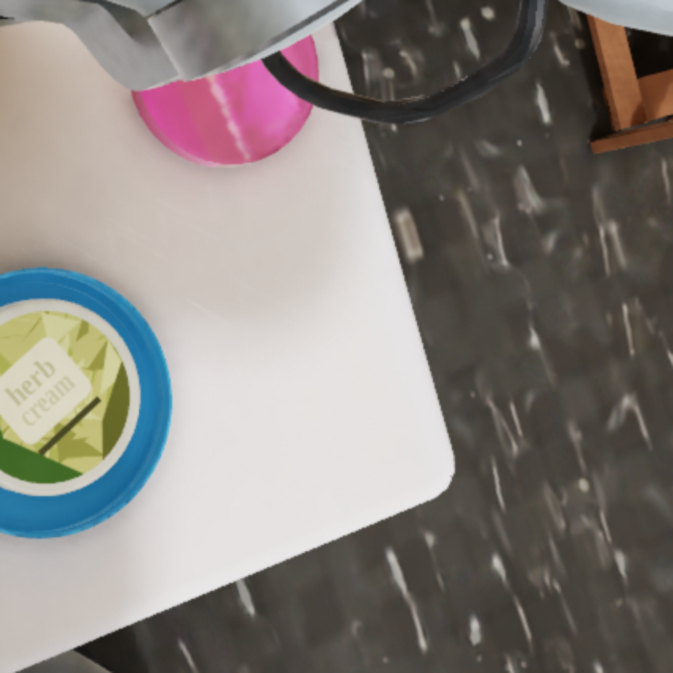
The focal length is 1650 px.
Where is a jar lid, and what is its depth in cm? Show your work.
Pixel: (43, 424)
Edges: (41, 298), (41, 496)
Size in the image = 496 - 298 = 198 px
True size ≈ 9.5 cm
Distance = focal length × true size / size in the image = 1650 × 9.5 / 198 = 79.2 cm
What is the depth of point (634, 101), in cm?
140.9
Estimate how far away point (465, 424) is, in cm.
140.7
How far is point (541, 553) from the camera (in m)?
1.424
